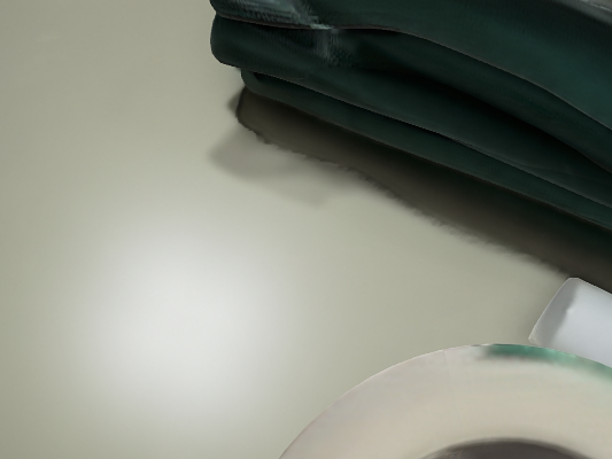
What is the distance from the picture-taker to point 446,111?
325 millimetres

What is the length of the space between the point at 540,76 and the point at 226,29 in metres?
0.13

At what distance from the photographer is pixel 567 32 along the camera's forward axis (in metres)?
0.26

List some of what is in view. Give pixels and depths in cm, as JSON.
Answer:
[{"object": "dark green folded fabric", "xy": [359, 107], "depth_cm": 37.1}]

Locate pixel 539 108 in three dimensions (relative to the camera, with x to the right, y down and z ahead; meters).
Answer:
(0.087, -0.045, 0.306)

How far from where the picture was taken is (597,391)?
0.552ft

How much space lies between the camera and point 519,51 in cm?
27.7

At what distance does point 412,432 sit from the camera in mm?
165

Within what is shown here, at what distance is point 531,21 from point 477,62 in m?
0.04

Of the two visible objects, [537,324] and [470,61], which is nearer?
[470,61]

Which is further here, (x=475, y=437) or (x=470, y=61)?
(x=470, y=61)

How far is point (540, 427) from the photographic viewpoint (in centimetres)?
16.5

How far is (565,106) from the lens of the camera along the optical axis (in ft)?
0.98

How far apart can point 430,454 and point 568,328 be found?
0.624ft

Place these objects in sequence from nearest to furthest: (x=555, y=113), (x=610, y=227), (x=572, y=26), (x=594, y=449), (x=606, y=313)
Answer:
1. (x=594, y=449)
2. (x=572, y=26)
3. (x=555, y=113)
4. (x=606, y=313)
5. (x=610, y=227)

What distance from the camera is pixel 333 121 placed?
394mm

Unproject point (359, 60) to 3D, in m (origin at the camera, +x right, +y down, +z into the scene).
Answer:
(0.022, -0.068, 0.330)

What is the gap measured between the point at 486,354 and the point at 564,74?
0.451 feet
